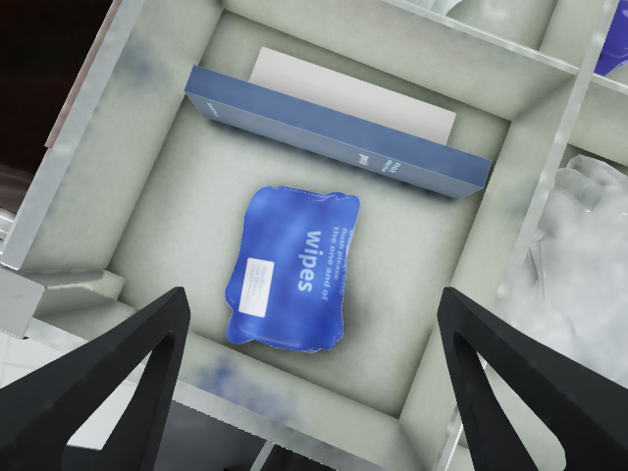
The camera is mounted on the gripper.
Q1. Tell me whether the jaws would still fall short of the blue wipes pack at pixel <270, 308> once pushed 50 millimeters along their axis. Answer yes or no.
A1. Yes

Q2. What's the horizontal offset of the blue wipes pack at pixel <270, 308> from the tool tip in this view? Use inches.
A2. Left by 1.1 inches

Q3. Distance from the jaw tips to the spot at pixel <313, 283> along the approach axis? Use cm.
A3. 7.1 centimeters

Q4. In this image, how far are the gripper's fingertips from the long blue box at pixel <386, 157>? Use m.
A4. 0.114 meters

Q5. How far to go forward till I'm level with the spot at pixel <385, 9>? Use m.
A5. 0.135 meters

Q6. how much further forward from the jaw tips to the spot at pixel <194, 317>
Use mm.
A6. 73 millimeters

